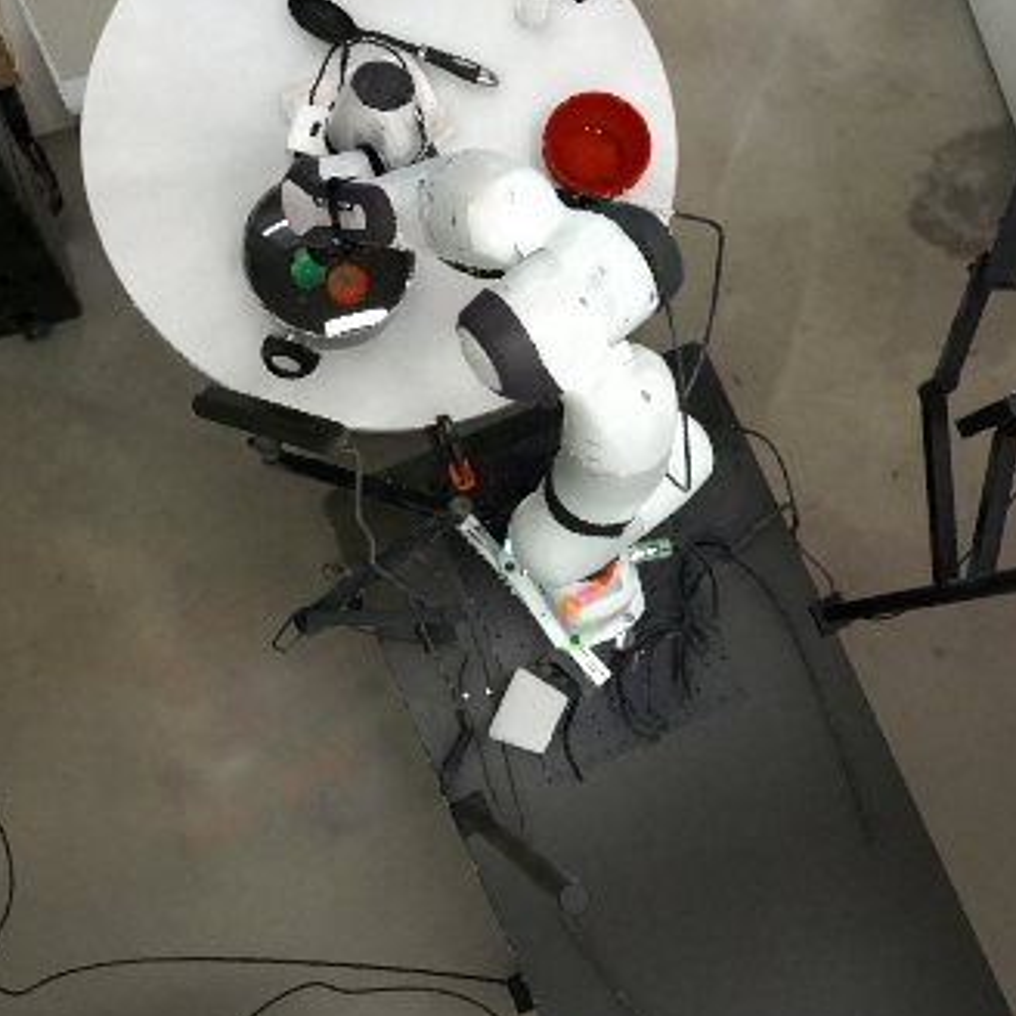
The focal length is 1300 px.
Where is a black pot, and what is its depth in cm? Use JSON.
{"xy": [302, 342], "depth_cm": 183.0}
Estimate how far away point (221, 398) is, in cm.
143.3
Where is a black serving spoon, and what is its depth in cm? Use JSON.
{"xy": [317, 13], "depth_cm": 198.6}
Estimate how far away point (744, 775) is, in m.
1.81
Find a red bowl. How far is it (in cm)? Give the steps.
Position in the image: (611, 159)
Edges: (542, 142), (649, 142)
Size in the image = 649 - 542 = 107 px
True size ~ 16.1 cm
Depth = focal length * true size / size in the image = 1300 * 16.1 / 107 = 195.6 cm
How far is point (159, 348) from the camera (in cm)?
265.4
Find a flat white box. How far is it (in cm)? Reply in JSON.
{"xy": [537, 710], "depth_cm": 176.4}
